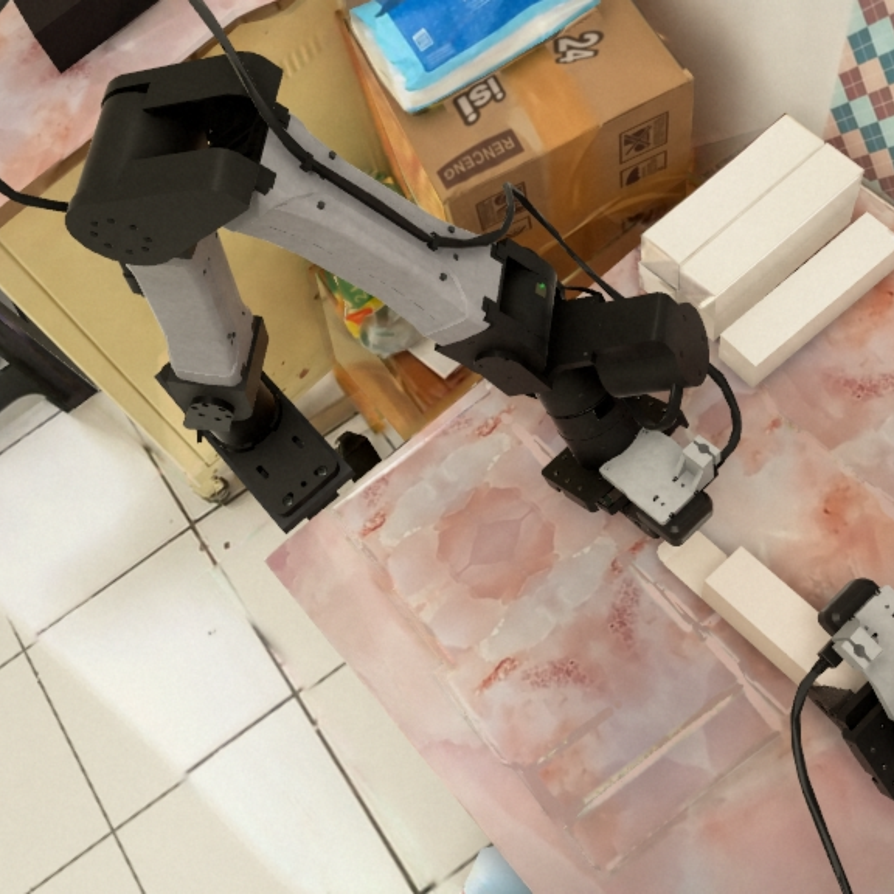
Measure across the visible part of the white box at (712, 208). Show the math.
Actual span ≈ 17.1 cm
Endpoints: (652, 269), (799, 122)
Span in pixels = √((799 − 652)² + (269 − 122)²) = 208 px
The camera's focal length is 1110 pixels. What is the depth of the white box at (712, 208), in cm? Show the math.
Depth = focal length × actual span / span in pixels = 1110 × 17.1 / 208 = 91.3 cm
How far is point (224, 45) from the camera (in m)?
0.569
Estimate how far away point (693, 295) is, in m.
0.914
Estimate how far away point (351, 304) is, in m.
1.165
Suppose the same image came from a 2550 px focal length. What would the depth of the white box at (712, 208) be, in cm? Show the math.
Depth = focal length × actual span / span in pixels = 2550 × 17.1 / 208 = 209.6 cm
